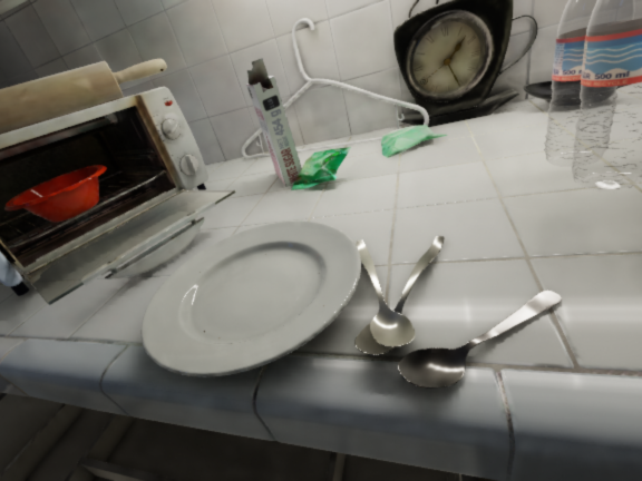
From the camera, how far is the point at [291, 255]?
About 353 millimeters.

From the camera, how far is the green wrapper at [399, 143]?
About 565 millimeters.

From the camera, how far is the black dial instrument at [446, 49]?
About 556 millimeters.

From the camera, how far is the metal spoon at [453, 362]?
About 214 millimeters.

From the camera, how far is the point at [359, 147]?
About 646 millimeters.

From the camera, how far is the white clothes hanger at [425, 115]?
About 605 millimeters.

